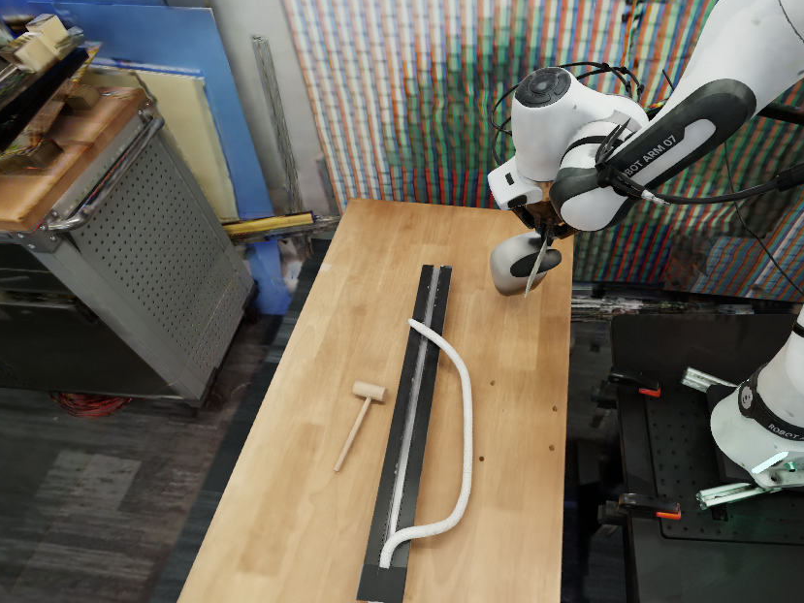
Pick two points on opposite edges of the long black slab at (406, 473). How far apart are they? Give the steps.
Actual size ~ 6.9 cm
Edge pixels: (382, 469), (421, 476)
Size in the image = sqrt((421 - 382)**2 + (476 - 469)**2) = 40 px
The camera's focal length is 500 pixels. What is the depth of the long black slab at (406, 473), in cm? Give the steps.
Depth = focal length * actual size / size in the image = 500 * 6.9 / 40 = 86.2 cm
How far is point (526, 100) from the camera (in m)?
0.617
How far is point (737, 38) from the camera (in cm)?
43.9
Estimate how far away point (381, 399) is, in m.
0.963
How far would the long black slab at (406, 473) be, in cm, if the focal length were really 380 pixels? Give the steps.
Depth = focal length * actual size / size in the image = 380 * 6.9 / 40 = 65.5 cm
